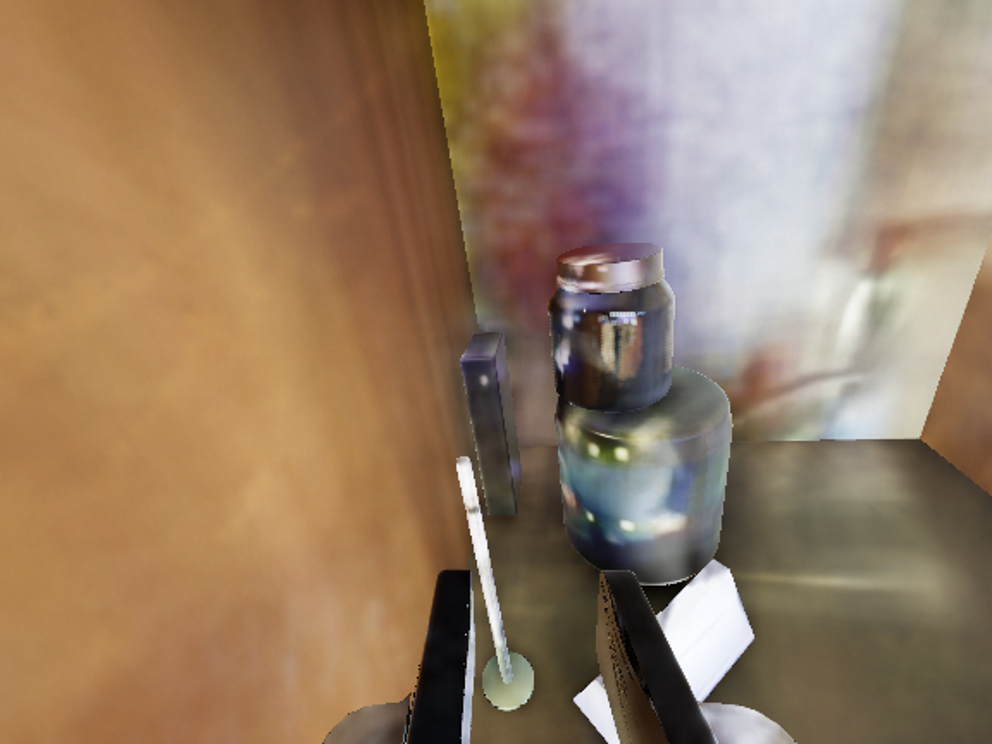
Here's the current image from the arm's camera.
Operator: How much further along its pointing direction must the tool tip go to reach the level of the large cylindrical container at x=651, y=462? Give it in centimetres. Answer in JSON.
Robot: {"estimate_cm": 11.3}
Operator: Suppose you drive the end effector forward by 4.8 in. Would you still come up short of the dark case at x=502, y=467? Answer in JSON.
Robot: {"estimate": true}
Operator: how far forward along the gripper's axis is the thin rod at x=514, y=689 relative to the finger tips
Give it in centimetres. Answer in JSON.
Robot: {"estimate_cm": 8.8}
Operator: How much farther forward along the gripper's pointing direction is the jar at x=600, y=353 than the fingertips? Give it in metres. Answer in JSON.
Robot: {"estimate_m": 0.130}
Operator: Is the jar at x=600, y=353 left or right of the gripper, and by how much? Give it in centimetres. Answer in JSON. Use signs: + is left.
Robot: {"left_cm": -4.4}
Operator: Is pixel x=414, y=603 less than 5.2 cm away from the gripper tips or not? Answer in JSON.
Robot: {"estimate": false}
